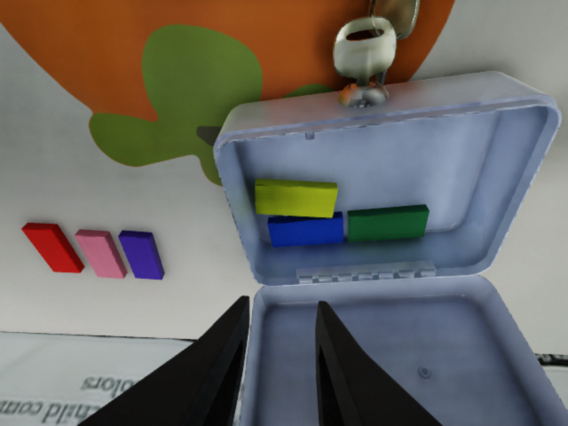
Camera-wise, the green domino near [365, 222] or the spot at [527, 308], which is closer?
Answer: The green domino near [365, 222]
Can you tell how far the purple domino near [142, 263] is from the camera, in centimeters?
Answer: 20.6 centimetres
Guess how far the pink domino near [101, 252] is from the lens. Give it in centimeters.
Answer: 20.1 centimetres
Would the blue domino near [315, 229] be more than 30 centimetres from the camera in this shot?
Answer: No
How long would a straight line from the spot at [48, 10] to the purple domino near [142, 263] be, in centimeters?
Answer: 14.8 centimetres
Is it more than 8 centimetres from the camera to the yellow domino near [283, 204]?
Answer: Yes
